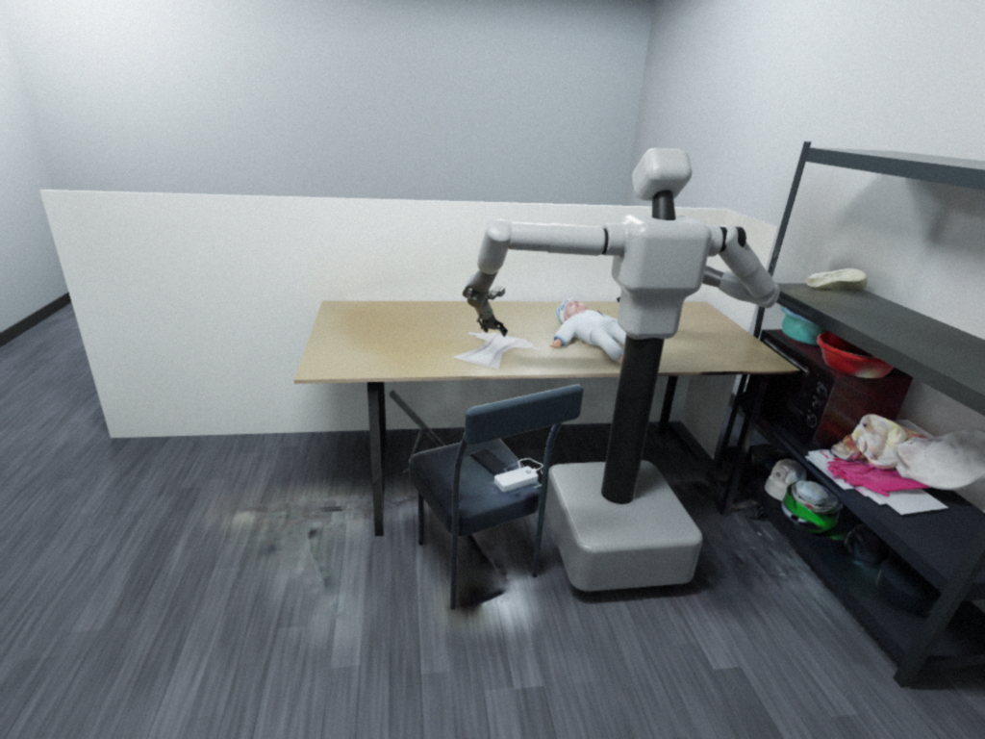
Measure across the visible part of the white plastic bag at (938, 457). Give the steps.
Physical span ≈ 19.4 cm
Edges: (938, 436), (938, 488)
Apparent span = 488 − 436 = 52 px
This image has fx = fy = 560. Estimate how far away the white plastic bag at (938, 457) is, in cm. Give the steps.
Depth = focal length × physical span ÷ apparent span = 560 × 19.4 ÷ 52 = 208.9 cm
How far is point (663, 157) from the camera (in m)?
1.687
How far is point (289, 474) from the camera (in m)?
2.657
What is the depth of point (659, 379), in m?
3.157
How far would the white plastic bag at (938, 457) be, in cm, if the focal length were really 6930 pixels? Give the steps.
Depth = focal length × physical span ÷ apparent span = 6930 × 19.4 ÷ 52 = 2585.4 cm
